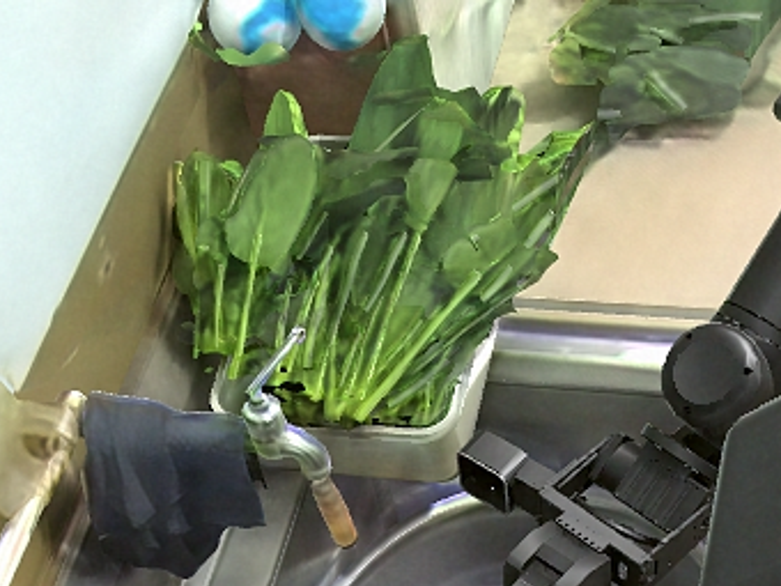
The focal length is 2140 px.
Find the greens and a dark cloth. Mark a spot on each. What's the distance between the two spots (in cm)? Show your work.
Greens: pixel (421, 253), depth: about 169.4 cm
Dark cloth: pixel (161, 481), depth: about 157.2 cm
Offset across the image: about 26.3 cm
Depth offset = 169.4 - 157.2 = 12.2 cm
Distance = sqrt(offset across the image^2 + depth offset^2) = sqrt(26.3^2 + 12.2^2) = 29.0 cm
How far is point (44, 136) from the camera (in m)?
1.549
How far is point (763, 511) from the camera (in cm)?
104.0
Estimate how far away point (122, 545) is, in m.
1.622
